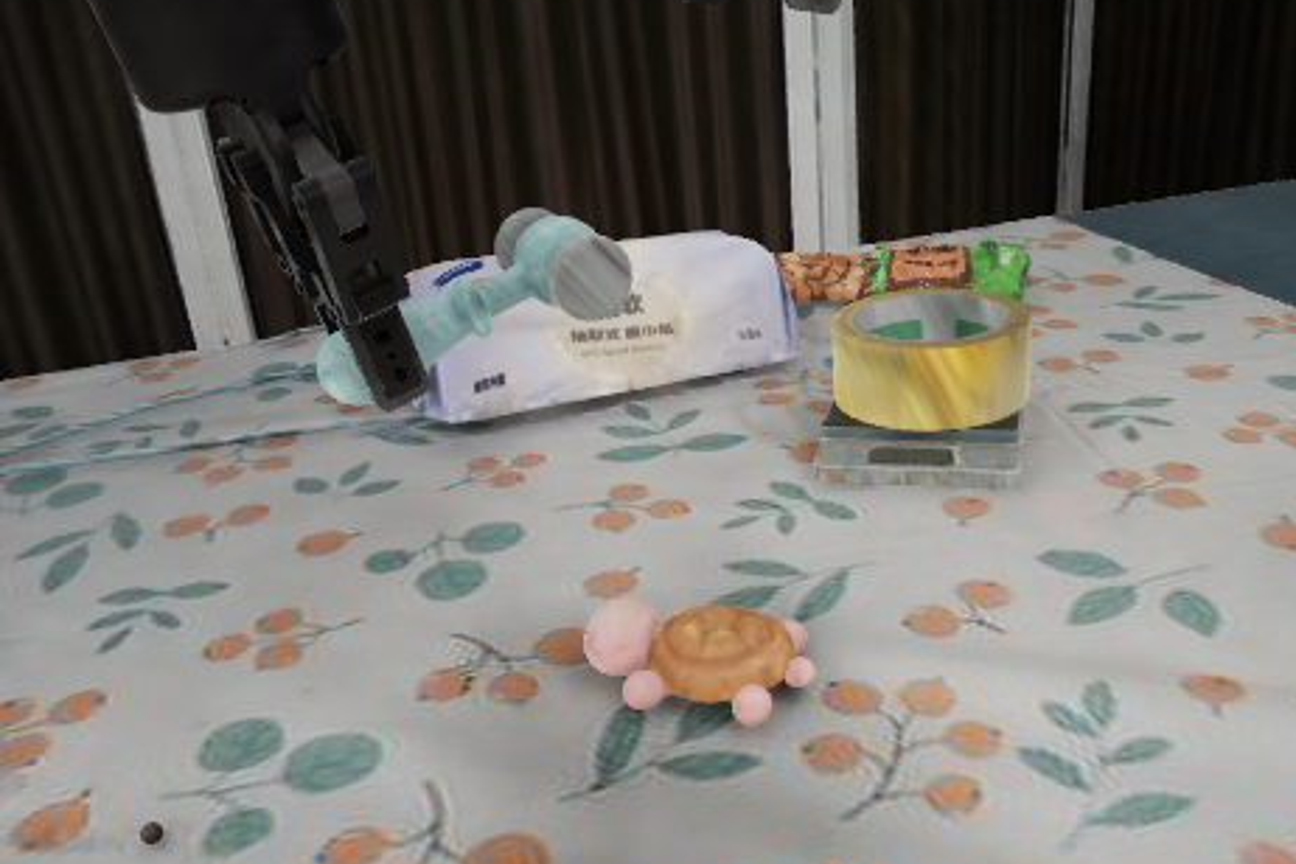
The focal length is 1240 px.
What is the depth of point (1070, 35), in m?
1.398
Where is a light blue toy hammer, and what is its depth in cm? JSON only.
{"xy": [548, 267], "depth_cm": 49.4}
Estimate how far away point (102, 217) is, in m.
1.001
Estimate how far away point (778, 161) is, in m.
1.141
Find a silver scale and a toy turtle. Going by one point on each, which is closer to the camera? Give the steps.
Silver scale: pixel (910, 461), depth ≈ 59.5 cm
Toy turtle: pixel (730, 646), depth ≈ 43.7 cm
Comparison: 43.7 < 59.5
Answer: toy turtle
